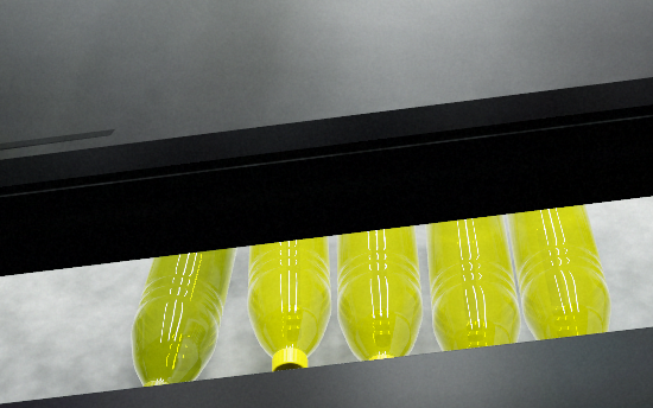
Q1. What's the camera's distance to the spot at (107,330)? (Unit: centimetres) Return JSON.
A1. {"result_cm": 121.2}

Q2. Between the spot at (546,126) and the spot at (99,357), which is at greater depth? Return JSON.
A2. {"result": "spot at (99,357)"}

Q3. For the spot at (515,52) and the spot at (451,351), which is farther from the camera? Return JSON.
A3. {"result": "spot at (451,351)"}

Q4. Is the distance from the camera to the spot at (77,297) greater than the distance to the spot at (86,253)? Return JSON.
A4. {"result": true}

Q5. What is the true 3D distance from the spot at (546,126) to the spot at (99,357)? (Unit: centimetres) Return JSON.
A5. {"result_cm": 80.8}

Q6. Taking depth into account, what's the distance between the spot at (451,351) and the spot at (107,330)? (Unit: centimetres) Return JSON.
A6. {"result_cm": 39.5}

